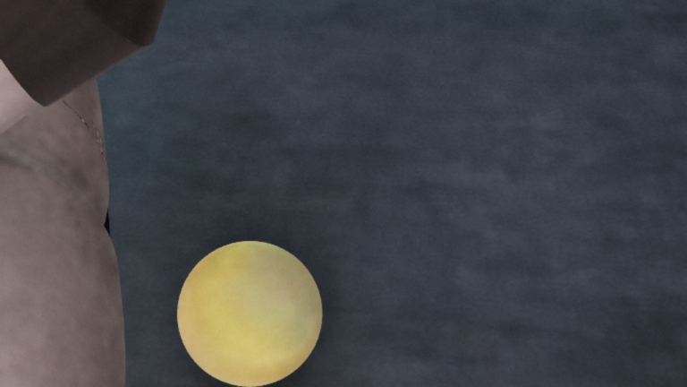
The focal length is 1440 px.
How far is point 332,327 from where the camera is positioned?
2.226ft

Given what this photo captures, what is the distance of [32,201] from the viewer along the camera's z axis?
374 millimetres

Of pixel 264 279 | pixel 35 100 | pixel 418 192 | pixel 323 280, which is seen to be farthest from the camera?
pixel 418 192

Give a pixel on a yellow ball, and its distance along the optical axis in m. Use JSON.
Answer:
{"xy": [257, 319], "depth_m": 0.605}

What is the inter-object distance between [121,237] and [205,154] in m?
0.082

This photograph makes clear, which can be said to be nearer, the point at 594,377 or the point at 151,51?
the point at 594,377

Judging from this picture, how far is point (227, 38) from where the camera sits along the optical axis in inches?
34.50

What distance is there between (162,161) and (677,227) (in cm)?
27.5

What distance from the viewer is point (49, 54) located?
303 millimetres

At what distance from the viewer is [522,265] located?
72.2 cm

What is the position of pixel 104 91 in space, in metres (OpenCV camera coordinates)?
(-0.137, -0.058, 0.823)

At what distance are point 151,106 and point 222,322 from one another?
23.9cm

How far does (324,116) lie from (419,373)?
0.678ft

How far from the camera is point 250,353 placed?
0.608m

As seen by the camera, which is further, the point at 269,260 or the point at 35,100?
the point at 269,260

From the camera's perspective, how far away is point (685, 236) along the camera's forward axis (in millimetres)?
748

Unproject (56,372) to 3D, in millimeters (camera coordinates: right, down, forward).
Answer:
(-67, 42, 337)

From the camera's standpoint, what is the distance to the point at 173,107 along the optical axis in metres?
0.814
